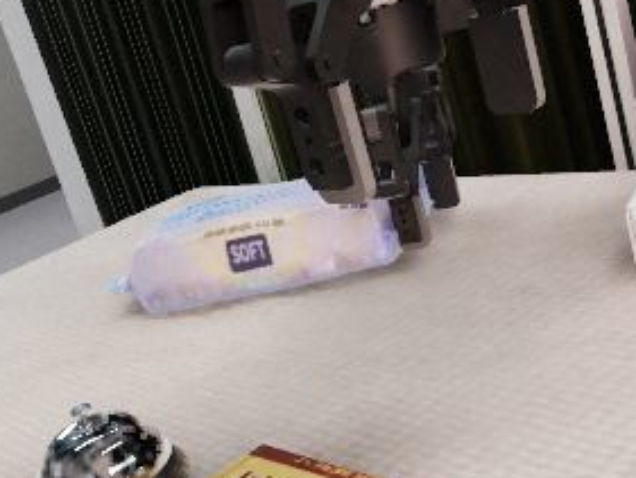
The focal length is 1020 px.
Estimate, in the real 3D scene, the distance from the surface at <514, 107> to the surface at <252, 53>. I need it in inches. Number only. 5.0
Estimate, in the real 3D scene, the distance from the tissue pack located at <256, 243> to the silver service bell located at <89, 465>. I need it in inches. Number only. 10.9
Estimate, in the real 3D scene, the distance from the surface at <503, 50> to the surface at <270, 270>. I need it in inches. Number only. 14.9
